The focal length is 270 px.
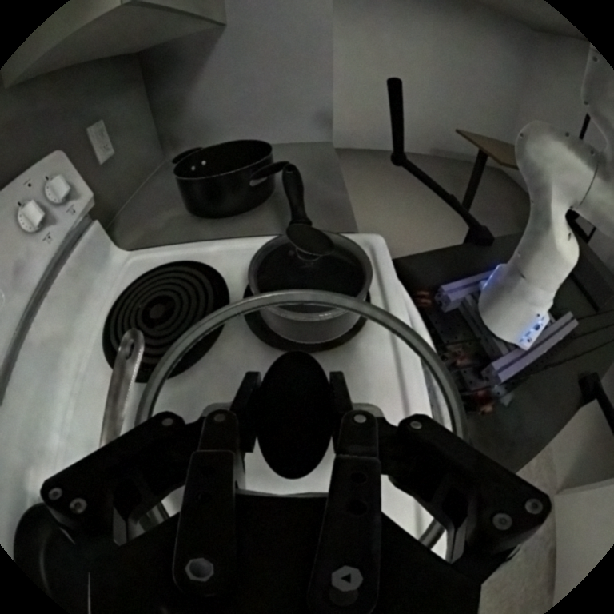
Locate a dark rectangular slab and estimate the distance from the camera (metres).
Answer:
(598, 293), 0.551 metres

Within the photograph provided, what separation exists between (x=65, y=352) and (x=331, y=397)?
46.1cm

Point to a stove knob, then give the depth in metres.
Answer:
(58, 190), 0.270 metres

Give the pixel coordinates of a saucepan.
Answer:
(292, 181)

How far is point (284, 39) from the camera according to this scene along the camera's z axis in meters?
0.514

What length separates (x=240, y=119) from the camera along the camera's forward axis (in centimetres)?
73.2

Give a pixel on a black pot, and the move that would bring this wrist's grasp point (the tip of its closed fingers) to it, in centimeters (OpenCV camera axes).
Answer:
(241, 184), offset (-11.8, -27.4, 33.2)

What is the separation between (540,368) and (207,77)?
1243 mm

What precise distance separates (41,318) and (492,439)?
0.814 meters

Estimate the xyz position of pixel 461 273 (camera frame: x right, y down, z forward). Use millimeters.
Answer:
(421, -90, 641)

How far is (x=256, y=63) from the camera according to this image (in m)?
0.575

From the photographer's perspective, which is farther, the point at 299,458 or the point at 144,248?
the point at 144,248

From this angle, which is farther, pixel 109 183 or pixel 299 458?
pixel 109 183

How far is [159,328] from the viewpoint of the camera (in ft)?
1.157

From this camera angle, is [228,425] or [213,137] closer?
[228,425]

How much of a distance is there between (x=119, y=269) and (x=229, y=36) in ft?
2.492

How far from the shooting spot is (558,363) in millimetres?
440

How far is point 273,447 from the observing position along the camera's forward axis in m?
0.101

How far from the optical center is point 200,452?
0.061 meters

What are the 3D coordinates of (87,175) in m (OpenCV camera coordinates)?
(-0.542, -0.325, 0.446)

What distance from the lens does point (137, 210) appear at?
23.31 inches
